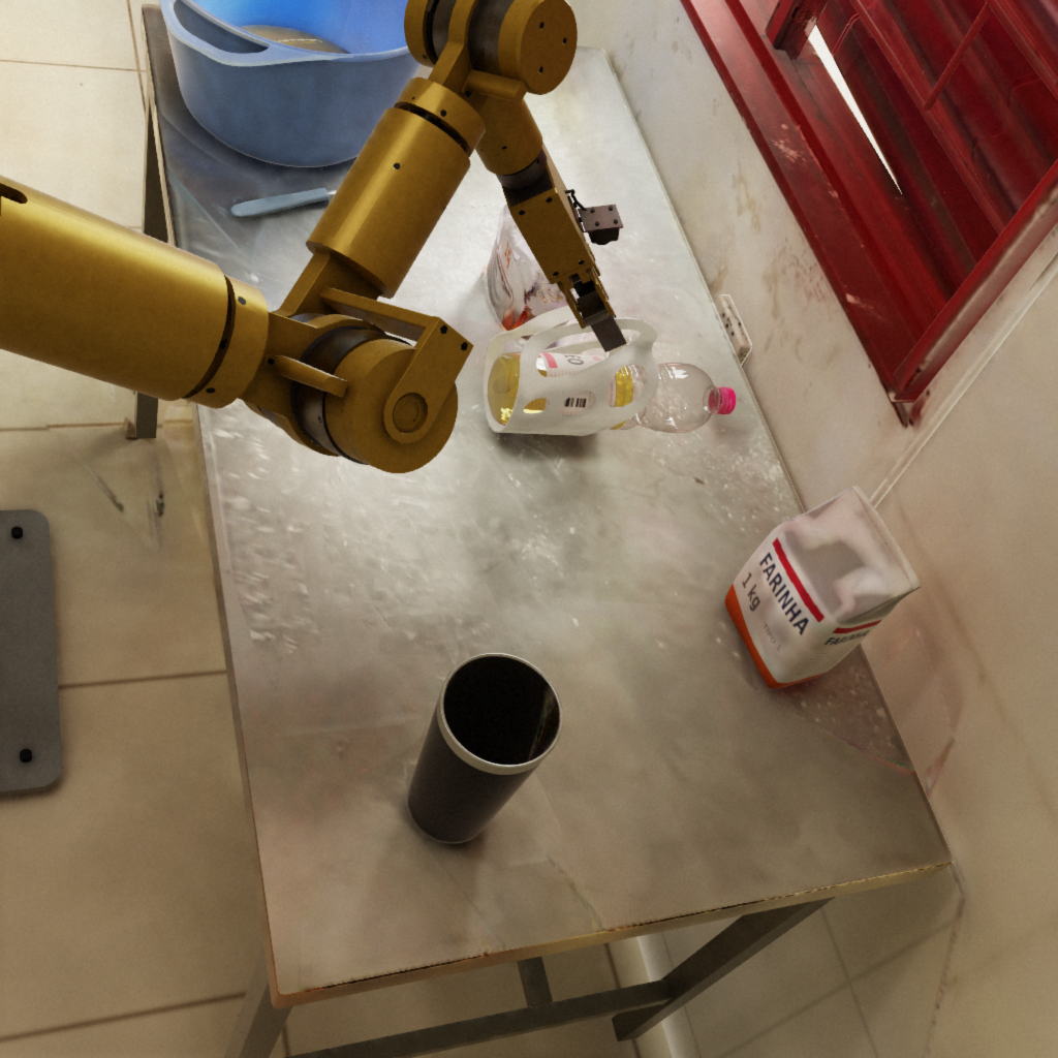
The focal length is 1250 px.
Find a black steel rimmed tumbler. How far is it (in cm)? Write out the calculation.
Position in the image: (450, 780)
Edges: (427, 732), (536, 768)
Size in the image = √((536 - 427)² + (768 - 732)²) = 115 px
Real size ≈ 8.4 cm
Depth = focal length · real size / size in the image = 1250 · 8.4 / 115 = 91.3 cm
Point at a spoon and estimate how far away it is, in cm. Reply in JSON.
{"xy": [244, 212], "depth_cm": 130.5}
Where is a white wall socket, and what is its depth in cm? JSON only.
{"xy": [726, 301], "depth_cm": 142.6}
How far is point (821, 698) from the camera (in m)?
1.161
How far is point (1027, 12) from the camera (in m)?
1.170
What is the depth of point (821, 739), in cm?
113.5
